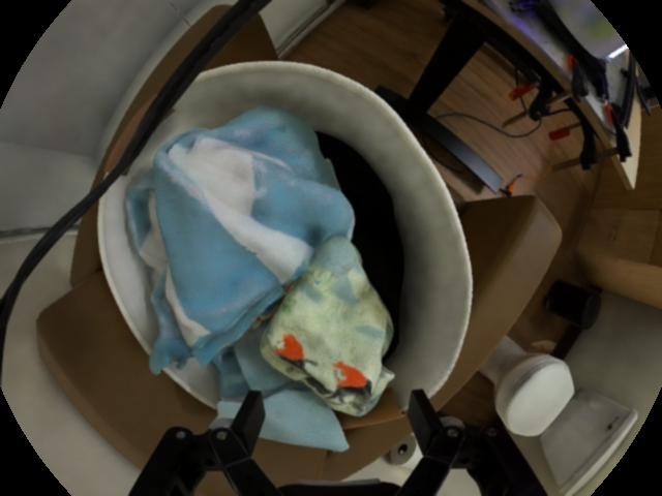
[request] What distance is the pale green cloth seen at x=328, y=350 from the camera at? Round it. Reply in plain English.
[reply] About 21 cm.
[request] Can you measure the black pedal bin seen at x=587, y=307 to the pale green cloth seen at x=328, y=350? Round it. Reply in plain English.
[reply] About 134 cm, straight-line.
[request] Which is at less depth: the black pedal bin seen at x=587, y=307 or pixel x=281, y=329? Reply in plain English.
[reply] Pixel x=281, y=329 is nearer.
[request] Does pixel x=555, y=191 fall at a range of less than 70 cm from the camera?
[reply] Nope.
[request] Say whether pixel x=597, y=227 sits closer to the lens than pixel x=276, y=292 does.
[reply] Nope.
[request] Depth reading at pixel x=518, y=259? Round it. Reply in plain English.
[reply] Somewhere near 29 cm.
[request] Now determine: pixel x=546, y=403 or pixel x=400, y=314, which is farther from the camera? Reply in plain English.
[reply] The farther one is pixel x=546, y=403.
